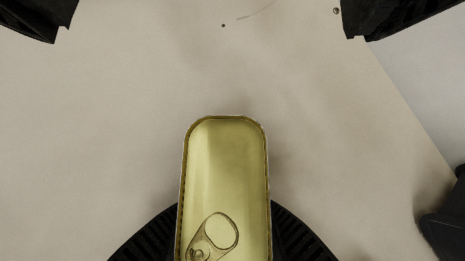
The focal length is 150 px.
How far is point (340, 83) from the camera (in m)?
0.23
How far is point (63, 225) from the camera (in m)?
0.12
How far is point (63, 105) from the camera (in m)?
0.14
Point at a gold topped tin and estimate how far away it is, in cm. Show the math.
Pixel: (223, 160)
Endpoints: (179, 187), (269, 187)
Apparent size = 269 - 179 = 90 px
Physical size ≈ 5.6 cm
Distance = focal length × physical size / apparent size = 150 × 5.6 / 90 = 9.3 cm
